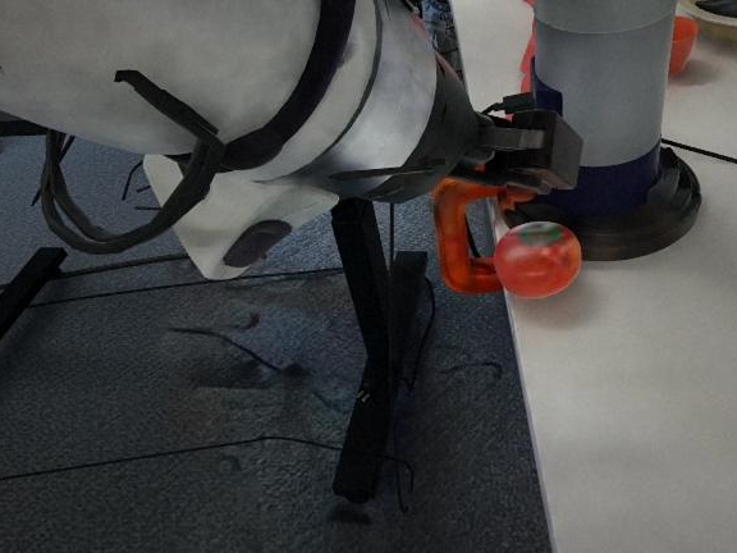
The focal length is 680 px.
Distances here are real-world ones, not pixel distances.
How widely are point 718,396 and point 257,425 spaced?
1082 millimetres

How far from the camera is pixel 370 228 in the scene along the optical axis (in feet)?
3.667

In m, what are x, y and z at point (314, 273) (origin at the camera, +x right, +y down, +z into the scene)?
(-0.132, -0.008, 1.671)

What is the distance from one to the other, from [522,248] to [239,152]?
11.82 inches

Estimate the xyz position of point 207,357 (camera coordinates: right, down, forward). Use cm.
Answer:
(-35.5, 18.0, 153.0)

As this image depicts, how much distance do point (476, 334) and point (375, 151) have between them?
4.037 feet

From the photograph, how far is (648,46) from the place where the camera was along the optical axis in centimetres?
42.6

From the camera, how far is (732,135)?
23.08 inches

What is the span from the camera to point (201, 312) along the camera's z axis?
5.381 ft

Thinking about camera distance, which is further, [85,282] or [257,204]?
[85,282]

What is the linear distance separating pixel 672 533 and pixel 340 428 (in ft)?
3.321

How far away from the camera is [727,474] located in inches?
14.51

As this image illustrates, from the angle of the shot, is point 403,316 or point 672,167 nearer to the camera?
point 672,167

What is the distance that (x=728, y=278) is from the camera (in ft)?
1.540

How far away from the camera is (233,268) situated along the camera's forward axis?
283mm

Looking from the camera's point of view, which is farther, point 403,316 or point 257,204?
point 403,316

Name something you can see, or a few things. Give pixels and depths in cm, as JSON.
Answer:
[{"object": "red tomato", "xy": [550, 264], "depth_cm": 45.5}]

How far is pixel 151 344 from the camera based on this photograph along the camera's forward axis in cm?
159.2
